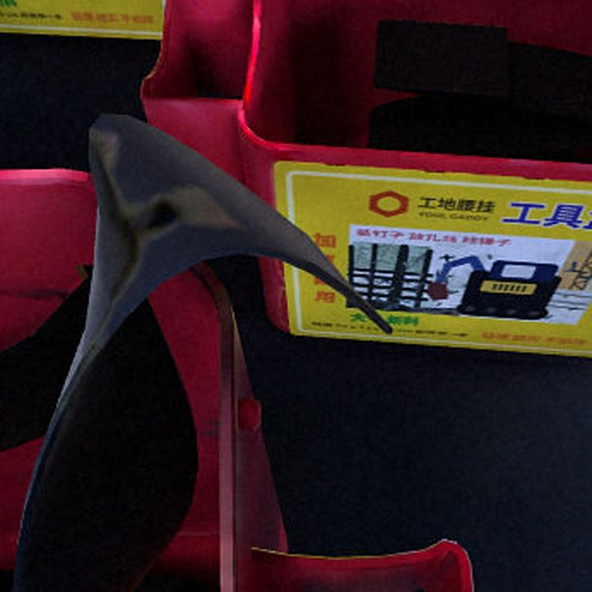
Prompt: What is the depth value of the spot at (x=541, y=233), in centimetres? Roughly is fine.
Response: About 22 centimetres.

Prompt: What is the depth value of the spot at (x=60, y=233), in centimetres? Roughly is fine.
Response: About 10 centimetres.

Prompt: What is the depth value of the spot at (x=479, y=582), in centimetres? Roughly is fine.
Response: About 25 centimetres.

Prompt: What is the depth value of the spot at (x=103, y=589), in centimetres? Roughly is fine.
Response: About 10 centimetres.

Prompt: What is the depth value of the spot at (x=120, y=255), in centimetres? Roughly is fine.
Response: About 8 centimetres.

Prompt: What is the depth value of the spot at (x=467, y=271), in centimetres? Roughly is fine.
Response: About 25 centimetres.

